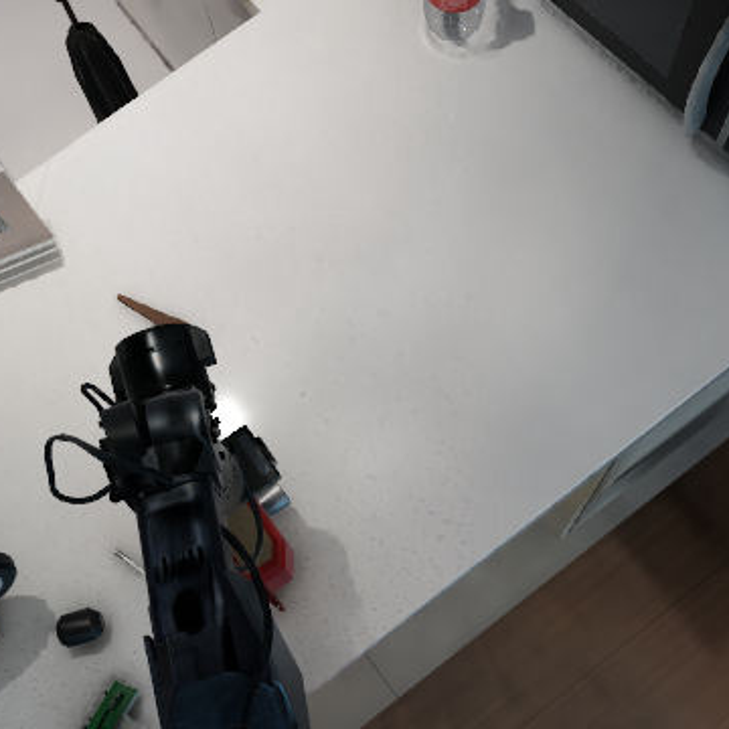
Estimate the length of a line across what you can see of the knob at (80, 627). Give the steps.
Real size: about 4.4 cm
Edges: (57, 634), (105, 620)
Size in the image = sqrt((105 - 57)^2 + (634 - 620)^2) = 50 px
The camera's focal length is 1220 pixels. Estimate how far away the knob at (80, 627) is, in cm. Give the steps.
Distance from the camera = focal length * real size / size in the image = 1220 * 4.4 / 50 = 107.4 cm
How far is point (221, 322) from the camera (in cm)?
121.0
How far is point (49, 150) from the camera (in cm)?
224.6
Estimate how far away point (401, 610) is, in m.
1.115
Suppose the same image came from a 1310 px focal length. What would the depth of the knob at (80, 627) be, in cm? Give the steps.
Distance from the camera = focal length * real size / size in the image = 1310 * 4.4 / 50 = 115.3 cm
